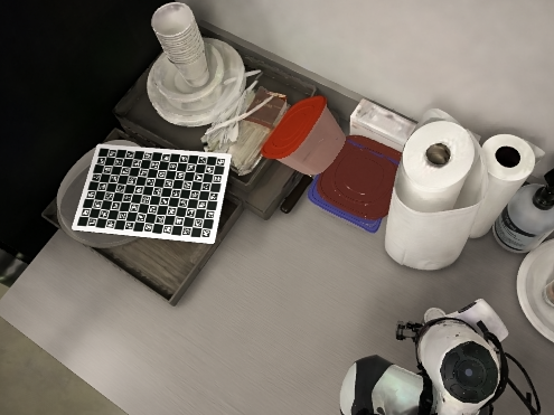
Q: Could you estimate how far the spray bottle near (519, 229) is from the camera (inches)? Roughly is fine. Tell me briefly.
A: The camera is 39 in from the spray bottle near (519, 229).
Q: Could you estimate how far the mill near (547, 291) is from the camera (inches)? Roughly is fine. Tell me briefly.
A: The camera is 40 in from the mill near (547, 291).
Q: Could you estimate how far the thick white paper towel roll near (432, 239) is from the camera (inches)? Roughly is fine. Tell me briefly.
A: The camera is 37 in from the thick white paper towel roll near (432, 239).
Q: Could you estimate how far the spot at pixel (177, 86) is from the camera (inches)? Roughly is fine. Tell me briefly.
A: The camera is 49 in from the spot at pixel (177, 86).
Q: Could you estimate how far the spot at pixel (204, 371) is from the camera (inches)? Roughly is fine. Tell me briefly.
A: The camera is 42 in from the spot at pixel (204, 371).
